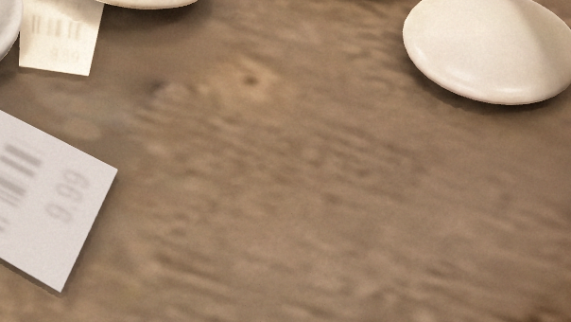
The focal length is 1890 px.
pixel (415, 12) camera range:
44.3 cm
camera-to-small cream paper label at (46, 43) distance:
42.5 cm
the white oval disc at (458, 33) depth from viewpoint:
43.4 cm
camera-nearest of pixel (45, 275) and pixel (542, 83):
Pixel (45, 275)
